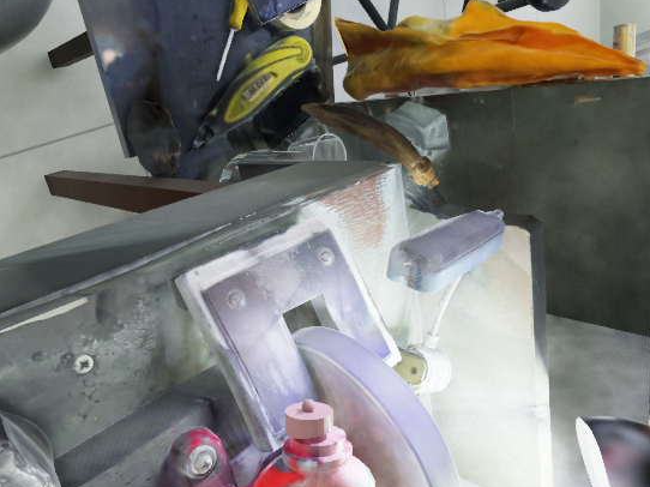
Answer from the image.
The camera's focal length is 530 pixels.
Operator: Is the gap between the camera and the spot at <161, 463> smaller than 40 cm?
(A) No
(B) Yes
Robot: B
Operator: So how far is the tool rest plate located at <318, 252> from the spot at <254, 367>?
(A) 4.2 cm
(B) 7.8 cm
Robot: B
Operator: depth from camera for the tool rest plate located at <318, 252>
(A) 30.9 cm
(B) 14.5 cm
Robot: A
